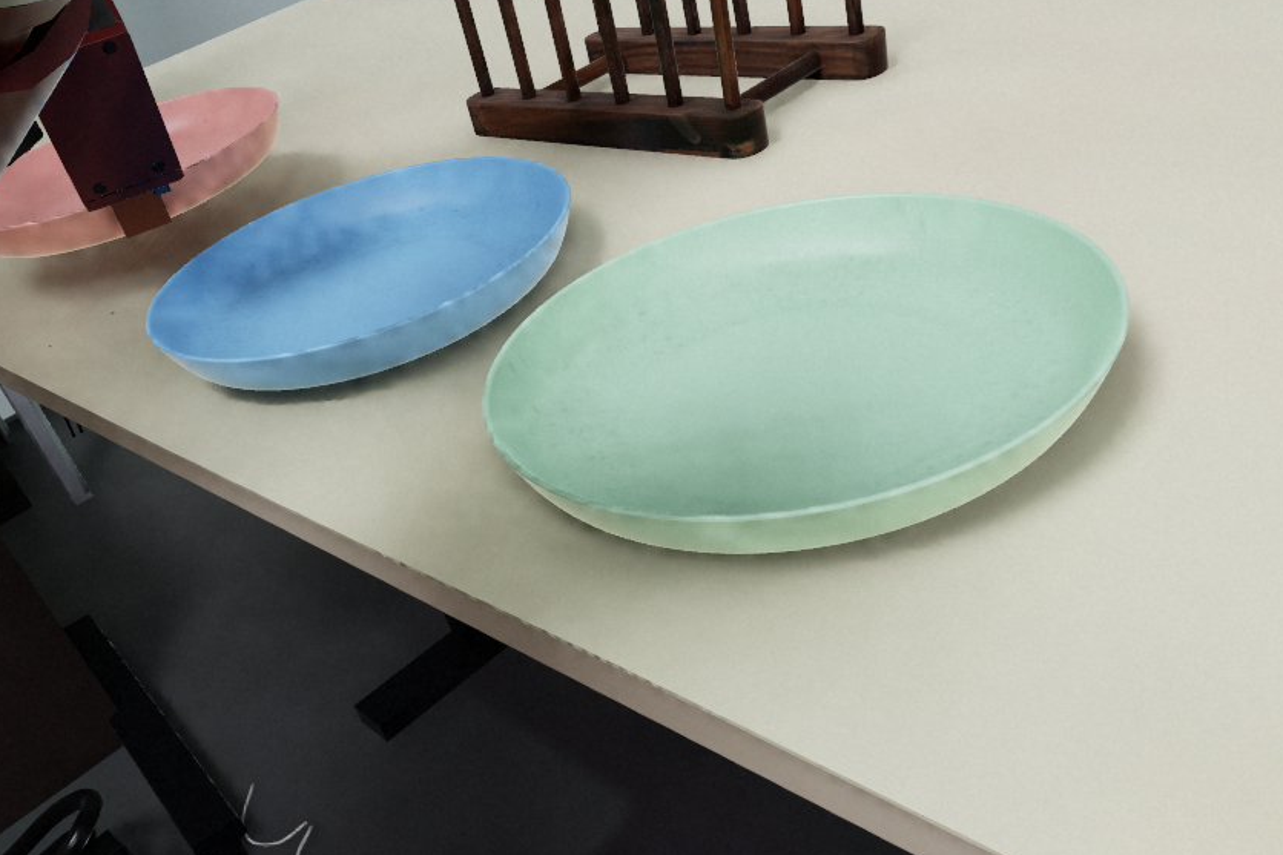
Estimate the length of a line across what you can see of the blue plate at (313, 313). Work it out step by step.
Physical size ≈ 19.0 cm
Edge pixels: (156, 346), (569, 208)
Size in pixels = √((569 − 156)² + (346 − 208)²) = 435 px
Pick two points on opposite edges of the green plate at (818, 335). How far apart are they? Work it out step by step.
Physical size ≈ 19.0 cm
Edge pixels: (489, 437), (1129, 309)
Size in pixels = √((1129 − 489)² + (437 − 309)²) = 653 px
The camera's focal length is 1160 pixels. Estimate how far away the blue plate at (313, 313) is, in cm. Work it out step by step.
Distance from the camera = focal length × physical size / size in pixels = 1160 × 19.0 / 435 = 50.7 cm
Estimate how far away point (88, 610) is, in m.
1.882
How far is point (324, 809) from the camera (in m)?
1.395
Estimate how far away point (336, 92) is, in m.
0.873
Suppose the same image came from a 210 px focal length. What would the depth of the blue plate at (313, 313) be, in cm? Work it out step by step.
Distance from the camera = focal length × physical size / size in pixels = 210 × 19.0 / 435 = 9.2 cm
